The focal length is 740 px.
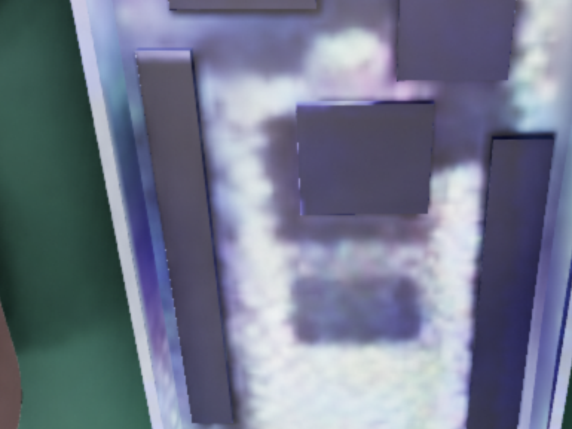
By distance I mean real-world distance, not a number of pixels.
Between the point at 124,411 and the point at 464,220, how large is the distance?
0.067 metres

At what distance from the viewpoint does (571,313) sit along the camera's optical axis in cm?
10.3

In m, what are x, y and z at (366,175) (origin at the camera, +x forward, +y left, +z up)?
(0.103, -0.011, 0.005)

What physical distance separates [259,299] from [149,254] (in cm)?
1.8

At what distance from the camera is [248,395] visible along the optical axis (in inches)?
4.83

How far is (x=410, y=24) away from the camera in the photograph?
0.093 meters

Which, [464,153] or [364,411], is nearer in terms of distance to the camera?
[464,153]

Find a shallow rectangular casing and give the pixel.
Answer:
[419, 337]

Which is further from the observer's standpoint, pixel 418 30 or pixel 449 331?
pixel 449 331

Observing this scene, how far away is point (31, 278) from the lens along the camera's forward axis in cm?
11.7

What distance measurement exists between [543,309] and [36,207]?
0.078 meters

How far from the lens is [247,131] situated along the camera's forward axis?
0.102 meters

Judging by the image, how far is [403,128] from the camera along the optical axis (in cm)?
9.9

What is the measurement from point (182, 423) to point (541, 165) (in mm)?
72

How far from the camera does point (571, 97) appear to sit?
0.098m

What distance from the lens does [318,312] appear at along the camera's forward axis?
11.5 centimetres

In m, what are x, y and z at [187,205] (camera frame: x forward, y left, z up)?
(0.106, 0.014, 0.001)
